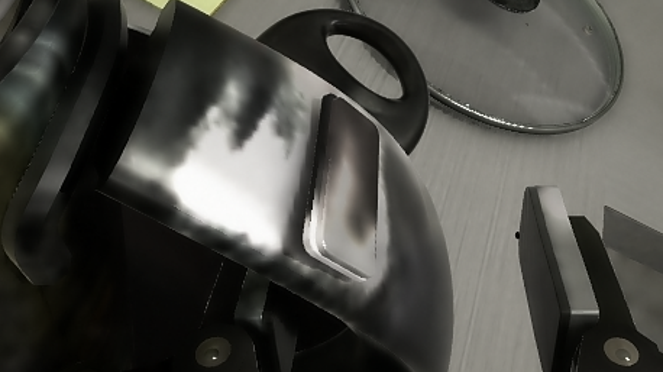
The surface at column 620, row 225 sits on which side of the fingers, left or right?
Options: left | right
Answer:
right
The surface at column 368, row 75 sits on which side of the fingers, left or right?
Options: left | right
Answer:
left
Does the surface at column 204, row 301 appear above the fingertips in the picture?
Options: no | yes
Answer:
no
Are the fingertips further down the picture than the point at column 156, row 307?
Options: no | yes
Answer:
no
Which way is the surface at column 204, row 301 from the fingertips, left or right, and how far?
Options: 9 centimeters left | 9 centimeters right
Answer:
9 centimeters left
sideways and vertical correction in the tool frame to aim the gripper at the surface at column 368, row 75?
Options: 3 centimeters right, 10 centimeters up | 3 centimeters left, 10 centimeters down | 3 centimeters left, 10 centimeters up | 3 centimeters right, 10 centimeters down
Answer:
3 centimeters left, 10 centimeters down
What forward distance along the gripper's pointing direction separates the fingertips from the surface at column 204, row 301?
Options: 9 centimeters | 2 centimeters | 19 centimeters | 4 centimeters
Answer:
9 centimeters
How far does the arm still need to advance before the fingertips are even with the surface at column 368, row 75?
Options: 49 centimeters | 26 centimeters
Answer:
26 centimeters
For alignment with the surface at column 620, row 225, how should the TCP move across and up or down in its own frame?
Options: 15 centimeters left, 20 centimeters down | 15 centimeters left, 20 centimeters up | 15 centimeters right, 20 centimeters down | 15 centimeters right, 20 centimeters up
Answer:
15 centimeters right, 20 centimeters down
